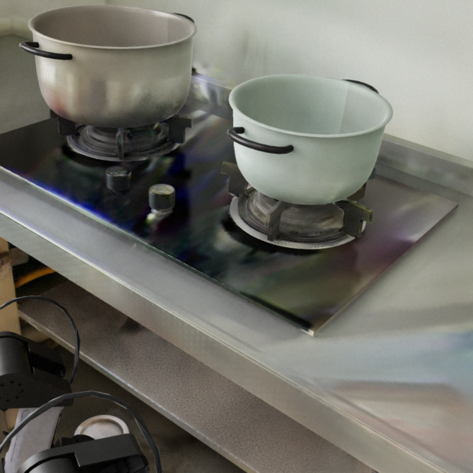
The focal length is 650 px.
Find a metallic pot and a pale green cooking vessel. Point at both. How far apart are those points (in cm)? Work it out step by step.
Metallic pot: at (76, 45), depth ≈ 100.2 cm
Pale green cooking vessel: at (289, 116), depth ≈ 104.7 cm
Offset in the image plane ≈ 34.5 cm
Depth offset = 104.7 − 100.2 = 4.5 cm
Total distance = √(offset in the image plane² + depth offset²) = √(34.5² + 4.5²) = 34.8 cm
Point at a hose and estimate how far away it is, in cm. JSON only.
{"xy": [21, 280], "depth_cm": 137.4}
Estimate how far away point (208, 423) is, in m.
1.124
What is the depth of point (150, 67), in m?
1.040
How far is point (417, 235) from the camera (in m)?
0.984
